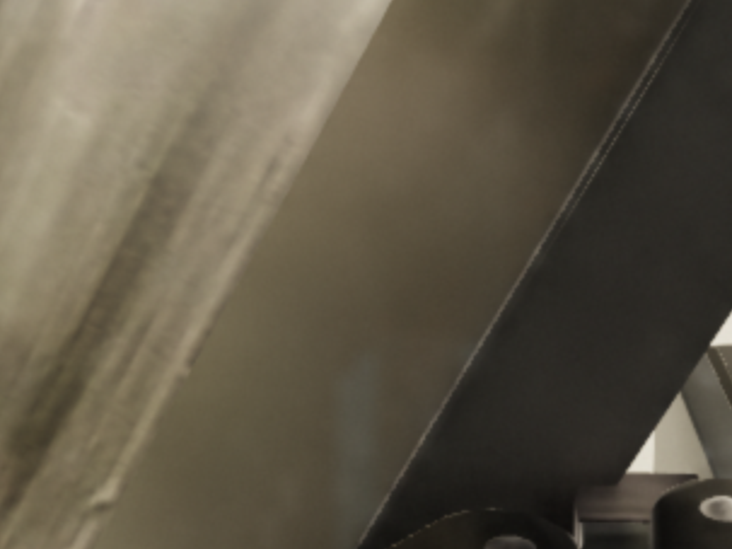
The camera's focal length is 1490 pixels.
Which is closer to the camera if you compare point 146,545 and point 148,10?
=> Point 146,545.
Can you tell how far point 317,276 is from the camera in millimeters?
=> ~225 mm.
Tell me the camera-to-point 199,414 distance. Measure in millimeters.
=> ~276 mm.
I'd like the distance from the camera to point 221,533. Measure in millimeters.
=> ~205 mm.
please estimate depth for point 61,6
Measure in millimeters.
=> ~905 mm.
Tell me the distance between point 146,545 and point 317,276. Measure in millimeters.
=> ~68 mm.
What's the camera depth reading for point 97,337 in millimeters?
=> ~990 mm.
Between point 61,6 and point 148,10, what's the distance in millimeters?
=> ~50 mm.
